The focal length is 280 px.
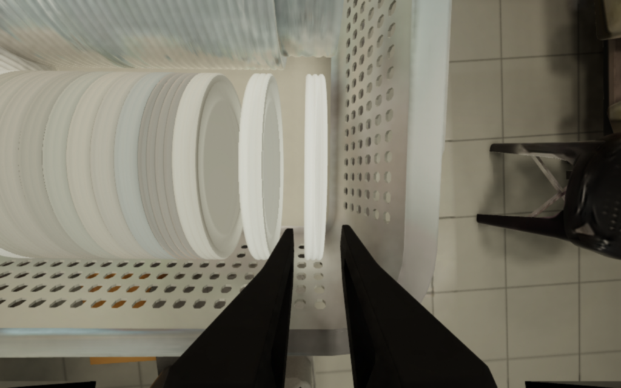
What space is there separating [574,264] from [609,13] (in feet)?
2.959

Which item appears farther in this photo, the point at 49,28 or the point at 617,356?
the point at 617,356

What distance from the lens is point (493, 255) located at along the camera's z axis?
3.693ft

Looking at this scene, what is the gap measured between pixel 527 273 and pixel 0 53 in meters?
1.499

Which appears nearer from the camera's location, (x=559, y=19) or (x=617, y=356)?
(x=559, y=19)

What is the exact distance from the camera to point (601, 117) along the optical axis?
1097 mm

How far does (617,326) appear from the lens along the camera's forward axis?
3.780 feet

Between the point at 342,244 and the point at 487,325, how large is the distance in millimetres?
1351

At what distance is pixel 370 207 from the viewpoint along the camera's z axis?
0.601 ft

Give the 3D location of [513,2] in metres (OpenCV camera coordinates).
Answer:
(0.779, -0.733, 1.064)

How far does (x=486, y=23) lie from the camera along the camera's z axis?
1067 mm

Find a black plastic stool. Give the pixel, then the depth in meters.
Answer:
(597,205), 0.713 meters

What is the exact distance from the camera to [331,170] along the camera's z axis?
253 millimetres

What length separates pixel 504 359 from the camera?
115.4 centimetres

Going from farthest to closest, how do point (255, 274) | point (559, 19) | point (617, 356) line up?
point (617, 356)
point (559, 19)
point (255, 274)

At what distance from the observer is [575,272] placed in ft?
3.724

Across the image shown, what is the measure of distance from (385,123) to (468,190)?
1111 millimetres

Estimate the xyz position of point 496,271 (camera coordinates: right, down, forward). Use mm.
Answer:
(759, 315, 1130)
